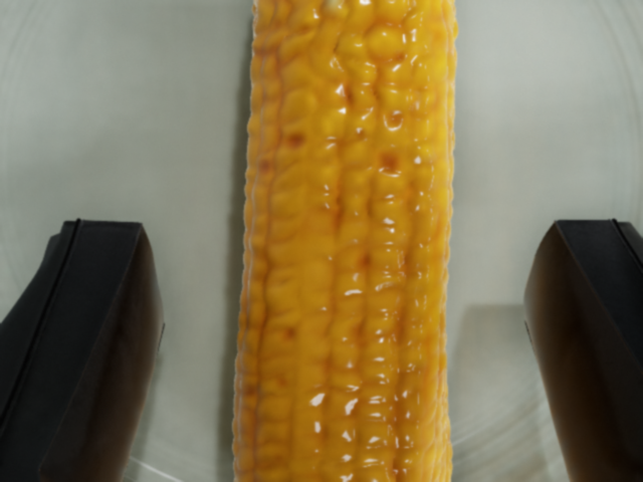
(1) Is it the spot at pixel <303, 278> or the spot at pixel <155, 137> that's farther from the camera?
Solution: The spot at pixel <155, 137>.
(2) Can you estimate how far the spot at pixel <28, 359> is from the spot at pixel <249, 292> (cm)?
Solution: 3.6cm.
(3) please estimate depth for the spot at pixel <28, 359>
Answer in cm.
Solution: 9.7cm.
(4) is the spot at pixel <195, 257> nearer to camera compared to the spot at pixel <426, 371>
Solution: No.
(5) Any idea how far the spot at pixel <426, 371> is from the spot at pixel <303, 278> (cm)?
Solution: 2.4cm.
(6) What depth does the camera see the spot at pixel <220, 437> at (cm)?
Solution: 15.5cm.
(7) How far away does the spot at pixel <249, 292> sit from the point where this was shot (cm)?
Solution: 11.9cm.
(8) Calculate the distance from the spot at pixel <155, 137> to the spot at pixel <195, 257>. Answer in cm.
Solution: 2.6cm.
